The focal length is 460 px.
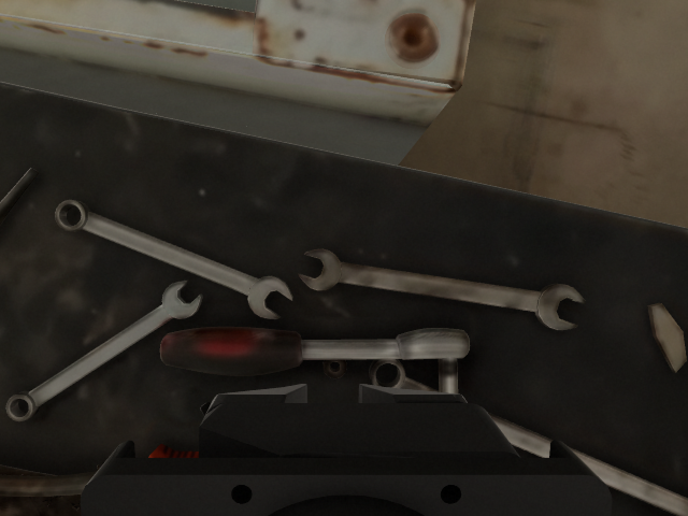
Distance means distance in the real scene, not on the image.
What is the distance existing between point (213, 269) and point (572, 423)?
191 millimetres

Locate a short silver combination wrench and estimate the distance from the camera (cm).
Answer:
[166,310], 22.0 cm

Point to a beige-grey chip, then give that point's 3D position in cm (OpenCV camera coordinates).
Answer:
(670, 345), at (15.7, 4.2, 23.2)

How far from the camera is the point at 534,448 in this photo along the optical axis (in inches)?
8.93

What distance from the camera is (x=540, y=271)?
0.764 feet

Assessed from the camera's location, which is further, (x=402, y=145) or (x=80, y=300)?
(x=402, y=145)

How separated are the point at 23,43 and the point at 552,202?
29.7cm

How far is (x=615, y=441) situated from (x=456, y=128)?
2.945 feet

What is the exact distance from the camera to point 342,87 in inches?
9.83

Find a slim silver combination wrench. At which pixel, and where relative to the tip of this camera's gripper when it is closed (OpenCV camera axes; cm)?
[126,233], offset (-10.1, -7.1, 2.6)

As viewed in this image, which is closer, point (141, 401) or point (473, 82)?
point (141, 401)

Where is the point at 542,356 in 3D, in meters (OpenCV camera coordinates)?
(0.097, 0.048, 0.233)

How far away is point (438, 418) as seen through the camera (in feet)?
0.362

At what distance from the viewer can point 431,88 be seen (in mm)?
234

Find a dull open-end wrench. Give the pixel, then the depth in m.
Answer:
(548, 297), 0.228 m

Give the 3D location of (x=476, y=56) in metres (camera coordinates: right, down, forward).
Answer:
(0.293, -0.446, 1.043)

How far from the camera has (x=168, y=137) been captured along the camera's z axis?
0.225 m

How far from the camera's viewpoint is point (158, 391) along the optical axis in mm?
224

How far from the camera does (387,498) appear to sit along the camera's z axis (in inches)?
3.52

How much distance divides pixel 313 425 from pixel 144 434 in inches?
6.09

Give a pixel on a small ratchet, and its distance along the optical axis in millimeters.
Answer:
[192, 348], 203 millimeters
